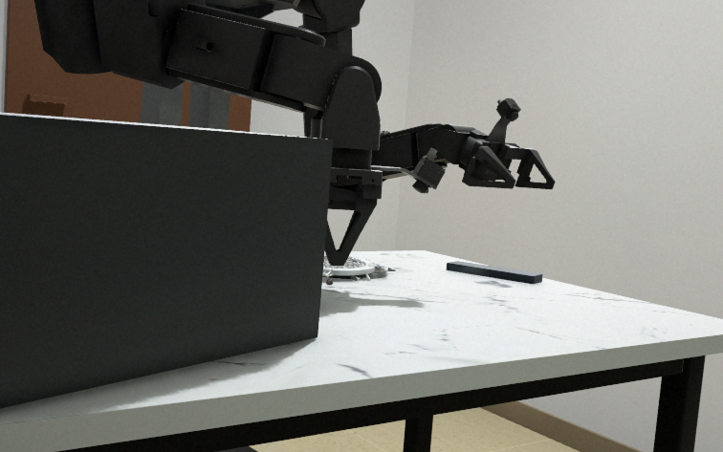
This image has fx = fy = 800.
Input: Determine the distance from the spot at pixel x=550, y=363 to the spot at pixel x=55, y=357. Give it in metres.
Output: 0.366 meters
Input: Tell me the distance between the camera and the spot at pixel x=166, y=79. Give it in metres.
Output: 0.838 meters
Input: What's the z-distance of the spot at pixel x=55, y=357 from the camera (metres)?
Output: 0.440 meters
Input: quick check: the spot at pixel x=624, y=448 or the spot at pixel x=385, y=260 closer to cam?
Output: the spot at pixel x=385, y=260
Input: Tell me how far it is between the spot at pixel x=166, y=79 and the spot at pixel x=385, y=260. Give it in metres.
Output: 0.404 meters
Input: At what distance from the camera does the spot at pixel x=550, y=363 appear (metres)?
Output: 0.625 meters
